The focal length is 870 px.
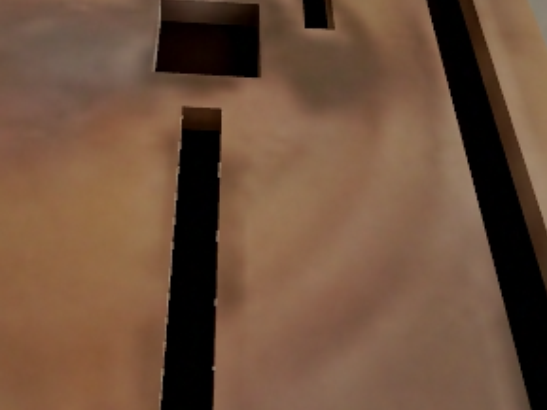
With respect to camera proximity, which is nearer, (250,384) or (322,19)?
(250,384)

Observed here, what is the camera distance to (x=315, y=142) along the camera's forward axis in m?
0.077

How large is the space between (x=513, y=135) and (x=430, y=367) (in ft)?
0.093

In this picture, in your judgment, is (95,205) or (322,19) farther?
(322,19)

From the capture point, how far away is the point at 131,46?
8.4 centimetres

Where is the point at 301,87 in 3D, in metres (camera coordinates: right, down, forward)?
(0.003, -0.011, 0.083)

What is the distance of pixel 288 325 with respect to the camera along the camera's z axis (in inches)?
2.51

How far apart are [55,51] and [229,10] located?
0.065 ft

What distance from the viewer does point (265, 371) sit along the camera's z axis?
6.1 centimetres

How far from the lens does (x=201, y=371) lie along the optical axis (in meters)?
0.064

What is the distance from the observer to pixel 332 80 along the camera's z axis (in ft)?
0.275

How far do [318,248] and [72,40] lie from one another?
0.034 metres

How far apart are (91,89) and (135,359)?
30mm

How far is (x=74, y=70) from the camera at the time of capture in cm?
8.1

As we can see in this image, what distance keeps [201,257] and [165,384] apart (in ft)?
0.040

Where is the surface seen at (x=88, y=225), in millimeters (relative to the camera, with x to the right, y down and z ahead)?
(-15, 2, 68)

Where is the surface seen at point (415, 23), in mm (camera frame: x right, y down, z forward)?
(15, -19, 92)

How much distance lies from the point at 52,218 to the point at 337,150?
2.5 cm

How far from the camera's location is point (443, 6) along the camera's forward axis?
3.93 inches

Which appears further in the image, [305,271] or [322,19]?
[322,19]

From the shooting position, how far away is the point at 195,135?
0.266 ft
